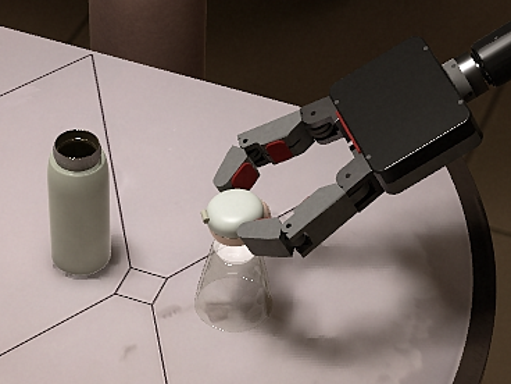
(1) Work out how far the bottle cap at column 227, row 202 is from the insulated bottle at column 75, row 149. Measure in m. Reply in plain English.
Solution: The distance of the bottle cap at column 227, row 202 from the insulated bottle at column 75, row 149 is about 0.2 m.
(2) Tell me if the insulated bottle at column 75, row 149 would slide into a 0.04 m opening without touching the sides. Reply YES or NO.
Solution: NO
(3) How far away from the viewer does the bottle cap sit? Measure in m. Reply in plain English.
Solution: The image puts the bottle cap at a depth of 1.8 m.
